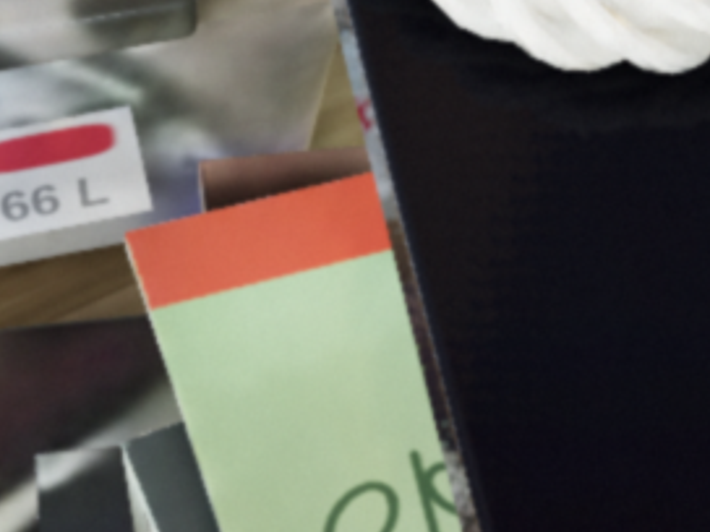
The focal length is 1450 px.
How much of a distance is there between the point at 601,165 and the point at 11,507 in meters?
0.605

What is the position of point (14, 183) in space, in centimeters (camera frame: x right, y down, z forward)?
(-16.9, -4.1, 70.9)

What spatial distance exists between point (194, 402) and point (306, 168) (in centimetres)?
14.8

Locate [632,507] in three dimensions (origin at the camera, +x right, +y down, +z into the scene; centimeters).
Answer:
(2.8, 2.4, 14.9)

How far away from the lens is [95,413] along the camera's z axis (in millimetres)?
762

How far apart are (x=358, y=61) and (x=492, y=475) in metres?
0.060

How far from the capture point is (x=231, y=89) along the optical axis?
2.388 feet

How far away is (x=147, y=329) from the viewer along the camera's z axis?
0.795 metres

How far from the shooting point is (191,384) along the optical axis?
1.207 feet

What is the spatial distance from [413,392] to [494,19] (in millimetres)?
199

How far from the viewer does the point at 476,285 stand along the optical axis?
16.4cm

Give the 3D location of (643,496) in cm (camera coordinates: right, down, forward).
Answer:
(2.9, 2.4, 15.0)

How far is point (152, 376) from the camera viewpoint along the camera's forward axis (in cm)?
77.8

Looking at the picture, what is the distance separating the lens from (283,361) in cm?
37.4

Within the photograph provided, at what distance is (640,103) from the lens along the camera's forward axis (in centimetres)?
18.1

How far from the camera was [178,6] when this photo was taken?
619mm
